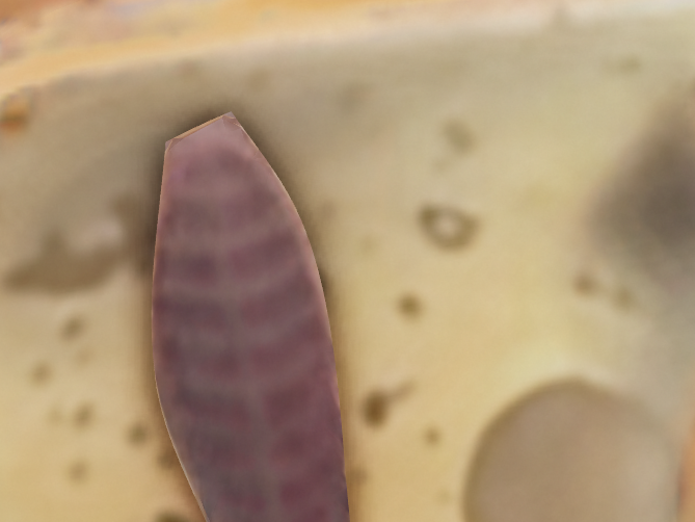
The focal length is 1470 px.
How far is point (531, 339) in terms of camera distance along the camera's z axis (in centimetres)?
28.5

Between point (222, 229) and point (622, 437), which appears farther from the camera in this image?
point (622, 437)

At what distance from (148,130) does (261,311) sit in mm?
44

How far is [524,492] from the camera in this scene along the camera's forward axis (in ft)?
0.93

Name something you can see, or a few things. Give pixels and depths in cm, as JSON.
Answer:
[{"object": "pink squeegee", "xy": [230, 375], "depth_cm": 26.1}]

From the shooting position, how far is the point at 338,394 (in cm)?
26.8

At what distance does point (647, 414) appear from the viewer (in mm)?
287

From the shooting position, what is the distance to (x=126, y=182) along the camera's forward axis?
279mm

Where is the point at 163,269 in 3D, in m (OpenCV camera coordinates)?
(-0.033, 0.002, 0.261)

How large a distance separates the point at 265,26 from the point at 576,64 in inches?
2.41

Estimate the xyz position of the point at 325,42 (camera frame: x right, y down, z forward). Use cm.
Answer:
(-0.4, -4.2, 28.3)

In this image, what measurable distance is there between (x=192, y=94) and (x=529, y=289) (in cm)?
7.5

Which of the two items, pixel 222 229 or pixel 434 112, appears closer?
pixel 222 229

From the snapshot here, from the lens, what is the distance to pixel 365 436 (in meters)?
0.28

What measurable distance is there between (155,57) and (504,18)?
68 mm

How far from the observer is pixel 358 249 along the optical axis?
28.3 cm

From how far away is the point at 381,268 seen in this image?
28.4 centimetres
